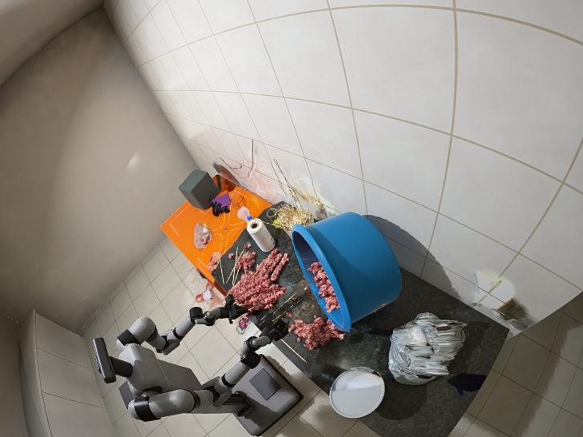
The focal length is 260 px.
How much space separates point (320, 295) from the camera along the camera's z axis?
3.980ft

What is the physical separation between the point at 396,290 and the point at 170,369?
971 millimetres

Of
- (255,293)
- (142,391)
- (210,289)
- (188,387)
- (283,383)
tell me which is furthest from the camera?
(210,289)

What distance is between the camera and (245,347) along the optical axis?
87.0 centimetres

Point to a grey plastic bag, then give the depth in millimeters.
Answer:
(422, 337), 848 millimeters

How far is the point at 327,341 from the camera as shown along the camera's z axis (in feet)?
3.53

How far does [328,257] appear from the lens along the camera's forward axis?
838 millimetres

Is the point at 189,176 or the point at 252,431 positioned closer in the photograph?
the point at 252,431

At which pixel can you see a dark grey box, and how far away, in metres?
[199, 196], 2.001 metres

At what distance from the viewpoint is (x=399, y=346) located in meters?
0.86

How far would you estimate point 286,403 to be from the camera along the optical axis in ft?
4.63

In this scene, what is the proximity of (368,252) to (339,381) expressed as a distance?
0.51 m

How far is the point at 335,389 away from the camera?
0.81 m

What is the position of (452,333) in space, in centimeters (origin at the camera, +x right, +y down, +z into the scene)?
(62.9, 45.4, 80.0)

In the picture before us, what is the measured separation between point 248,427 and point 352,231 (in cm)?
155.5

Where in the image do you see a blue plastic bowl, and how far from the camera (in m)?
(369, 260), 0.846 m

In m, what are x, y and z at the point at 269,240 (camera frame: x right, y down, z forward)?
(-0.126, 0.124, 1.471)

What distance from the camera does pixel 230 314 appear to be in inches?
43.23

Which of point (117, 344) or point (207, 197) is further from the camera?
point (207, 197)

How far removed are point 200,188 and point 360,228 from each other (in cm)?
149.6
